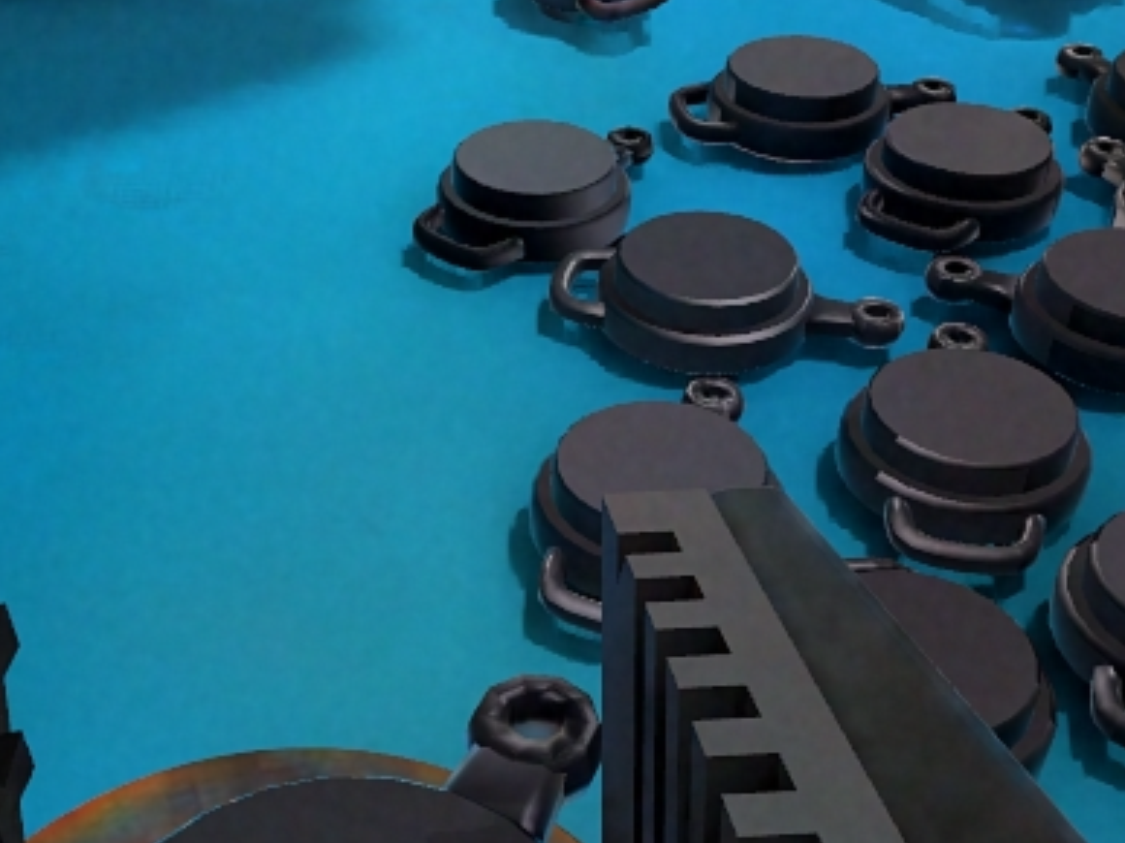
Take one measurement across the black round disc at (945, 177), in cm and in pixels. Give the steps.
Real size ≈ 2.5 cm
Opposite edges: (861, 177), (1063, 177)
Size in the image = 1063 - 861 = 202 px
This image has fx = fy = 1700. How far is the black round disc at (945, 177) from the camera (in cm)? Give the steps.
Depth = focal length · real size / size in the image = 1700 · 2.5 / 202 = 21.0 cm
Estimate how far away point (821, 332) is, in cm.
19.5
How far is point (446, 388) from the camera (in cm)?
19.1
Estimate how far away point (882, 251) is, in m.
0.214
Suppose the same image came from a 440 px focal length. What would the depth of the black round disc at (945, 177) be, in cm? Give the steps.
Depth = focal length · real size / size in the image = 440 · 2.5 / 202 = 5.4 cm
